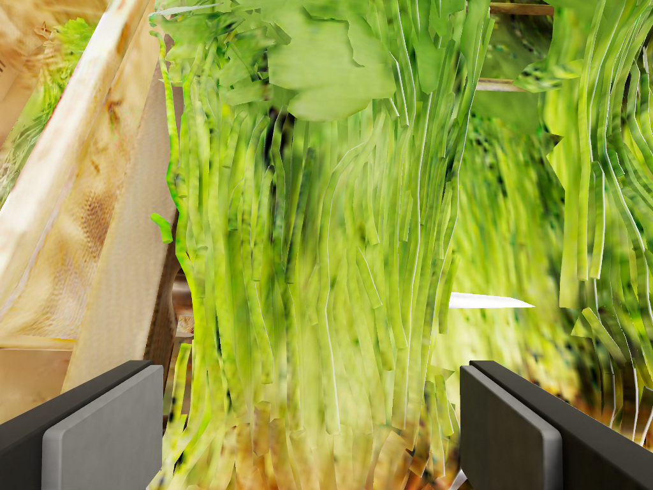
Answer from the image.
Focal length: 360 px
(1) The surface at (513, 106) vs the surface at (225, 264): is the first one nearer the camera? Answer yes or no.
Solution: No
(2) The surface at (490, 291) vs the surface at (242, 315): is the first one nearer the camera? Answer yes or no.
Solution: No
(3) The surface at (117, 268) vs the surface at (141, 9): is the first one nearer the camera? Answer yes or no.
Solution: Yes
